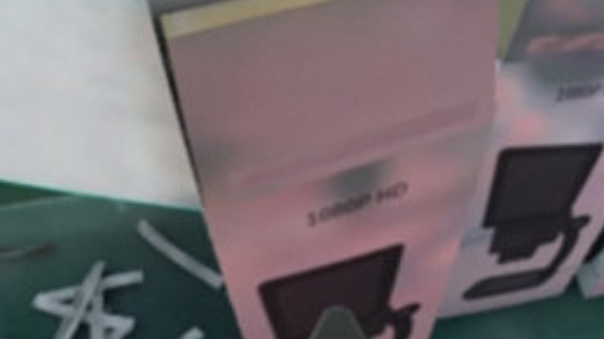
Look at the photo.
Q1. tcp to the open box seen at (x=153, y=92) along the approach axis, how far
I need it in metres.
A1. 0.111m.

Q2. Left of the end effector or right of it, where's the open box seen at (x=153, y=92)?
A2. Left.

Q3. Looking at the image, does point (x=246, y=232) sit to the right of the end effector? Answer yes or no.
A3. No.

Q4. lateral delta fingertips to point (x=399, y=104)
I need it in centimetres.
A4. Right: 1.9cm.

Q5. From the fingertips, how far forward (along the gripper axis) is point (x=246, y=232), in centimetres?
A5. 7.4cm.

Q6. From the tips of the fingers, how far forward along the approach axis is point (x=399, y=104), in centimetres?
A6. 7.7cm.

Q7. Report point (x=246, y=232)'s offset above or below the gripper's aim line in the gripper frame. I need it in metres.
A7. Down: 0.027m.

